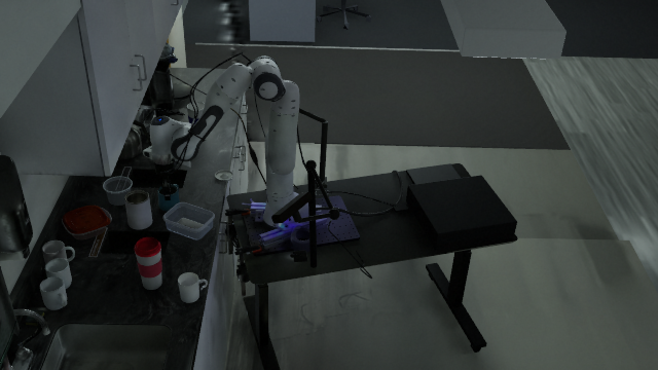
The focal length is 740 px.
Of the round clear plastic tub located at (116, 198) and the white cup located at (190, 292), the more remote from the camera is the round clear plastic tub.
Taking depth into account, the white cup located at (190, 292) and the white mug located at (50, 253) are 0.5 metres apart.
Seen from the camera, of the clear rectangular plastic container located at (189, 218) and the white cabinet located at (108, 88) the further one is the clear rectangular plastic container.
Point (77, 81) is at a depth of 2.2 metres.
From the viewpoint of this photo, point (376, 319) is 3.8 metres away.
